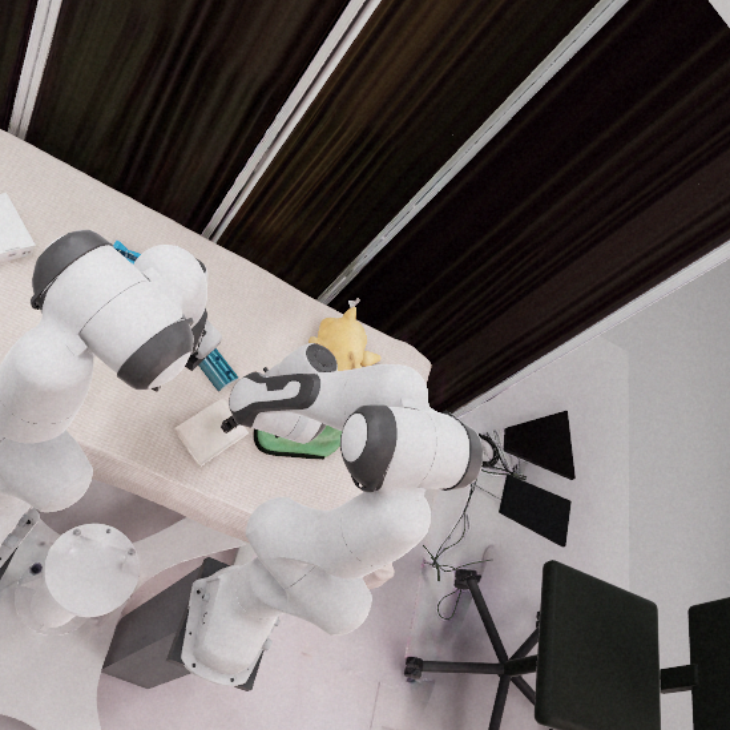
- The white box near [7, 233] is how far from the camera, in metres? Answer in a sentence.
- The range from the camera to the white box near [7, 233] is 1.66m.
- Tell me the distance from the camera to the surface at [407, 402]. Give it in metres. Answer in a sentence.
- From the viewpoint of this photo, the surface at [407, 402] is 1.17m away.
- Say the depth of the surface at [271, 511]. Give it in metres. Tell me briefly.
- The surface at [271, 511] sits 1.30m from the camera.
